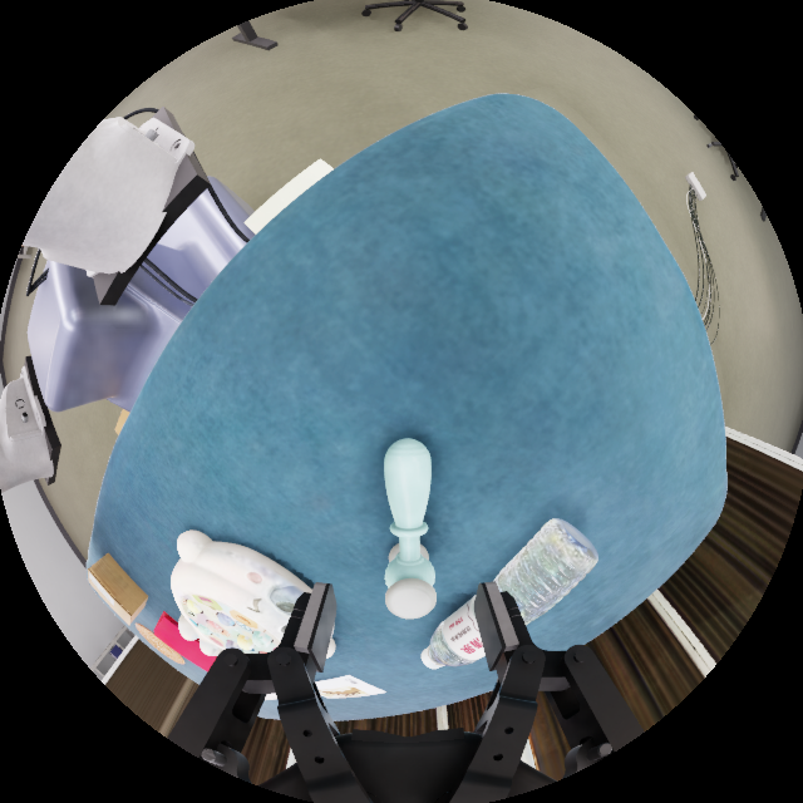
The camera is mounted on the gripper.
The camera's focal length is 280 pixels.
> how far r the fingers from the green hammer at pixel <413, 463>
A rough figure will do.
9 cm
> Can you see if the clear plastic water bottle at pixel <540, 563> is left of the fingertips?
no
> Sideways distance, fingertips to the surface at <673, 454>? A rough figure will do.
30 cm to the right
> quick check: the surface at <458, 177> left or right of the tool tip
right
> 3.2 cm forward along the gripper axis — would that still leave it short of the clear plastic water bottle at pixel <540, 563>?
yes
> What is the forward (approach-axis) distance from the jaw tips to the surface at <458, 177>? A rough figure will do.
11 cm
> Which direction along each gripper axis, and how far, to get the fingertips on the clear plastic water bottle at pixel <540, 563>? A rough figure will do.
11 cm to the right; 6 cm down; 7 cm forward
